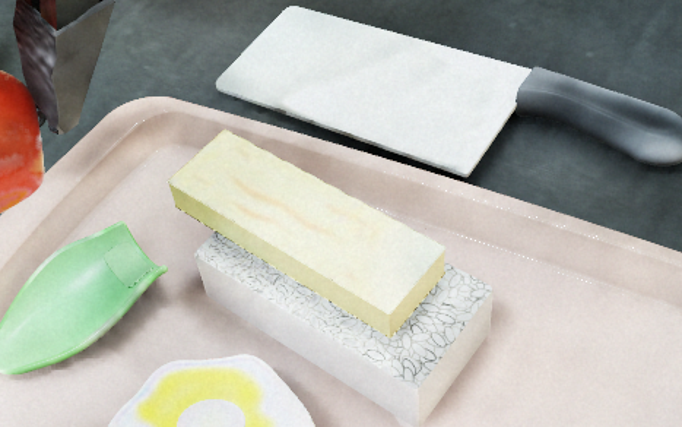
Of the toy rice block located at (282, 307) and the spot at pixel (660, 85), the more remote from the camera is the spot at pixel (660, 85).
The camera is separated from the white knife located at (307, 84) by 12.8 in.
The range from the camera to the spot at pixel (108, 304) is 10.6 in.
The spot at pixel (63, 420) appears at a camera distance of 9.9 in.
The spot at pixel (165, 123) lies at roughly 12.3 in from the camera.
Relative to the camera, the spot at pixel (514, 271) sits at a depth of 10.7 in.
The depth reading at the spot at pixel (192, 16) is 14.3 in.
